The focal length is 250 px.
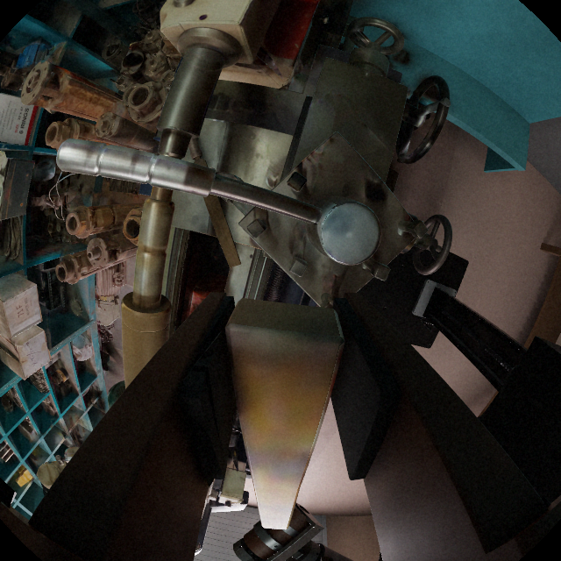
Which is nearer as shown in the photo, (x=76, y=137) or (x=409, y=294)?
(x=76, y=137)

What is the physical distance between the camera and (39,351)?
26.36 inches

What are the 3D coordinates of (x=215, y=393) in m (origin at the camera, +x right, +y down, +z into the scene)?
(-0.011, 0.019, 0.038)

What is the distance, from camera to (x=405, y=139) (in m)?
0.494

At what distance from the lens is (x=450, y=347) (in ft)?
4.934

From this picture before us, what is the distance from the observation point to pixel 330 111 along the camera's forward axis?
25.7cm

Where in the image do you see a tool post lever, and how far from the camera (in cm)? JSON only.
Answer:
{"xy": [355, 238], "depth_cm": 15.2}

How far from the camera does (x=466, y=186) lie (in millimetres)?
1189

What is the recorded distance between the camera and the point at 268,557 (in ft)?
0.753

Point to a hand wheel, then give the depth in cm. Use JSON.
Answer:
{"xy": [405, 133], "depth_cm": 48.6}

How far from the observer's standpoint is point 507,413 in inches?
10.03

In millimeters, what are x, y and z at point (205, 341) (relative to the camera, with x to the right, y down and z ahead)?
(-13, 11, 43)

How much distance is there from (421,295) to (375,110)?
3.057 feet

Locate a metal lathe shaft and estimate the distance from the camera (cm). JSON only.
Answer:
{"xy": [150, 287], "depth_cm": 27.0}

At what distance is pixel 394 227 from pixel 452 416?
214 millimetres

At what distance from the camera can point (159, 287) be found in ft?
0.928

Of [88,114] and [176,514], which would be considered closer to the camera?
[176,514]

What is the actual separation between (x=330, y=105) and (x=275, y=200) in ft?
0.691

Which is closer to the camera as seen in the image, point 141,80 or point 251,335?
point 251,335

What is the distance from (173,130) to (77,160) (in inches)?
6.41
